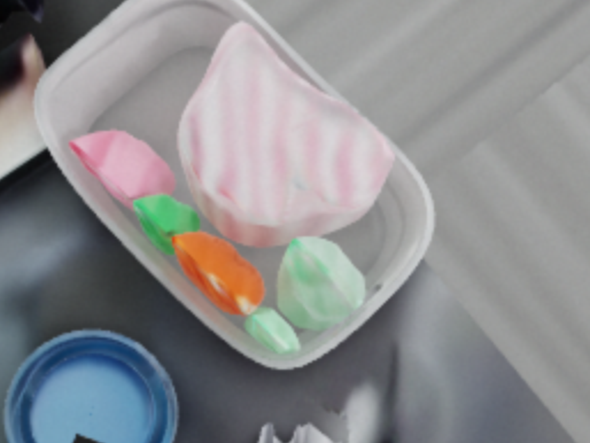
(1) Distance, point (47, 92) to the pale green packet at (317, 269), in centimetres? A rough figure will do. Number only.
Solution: 18
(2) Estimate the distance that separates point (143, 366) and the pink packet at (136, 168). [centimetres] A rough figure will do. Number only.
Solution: 12
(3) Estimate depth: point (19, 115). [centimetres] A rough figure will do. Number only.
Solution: 66
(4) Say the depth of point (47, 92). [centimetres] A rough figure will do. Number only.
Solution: 63
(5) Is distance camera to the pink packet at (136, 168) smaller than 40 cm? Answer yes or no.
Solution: No
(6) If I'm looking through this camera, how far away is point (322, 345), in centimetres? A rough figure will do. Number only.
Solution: 61
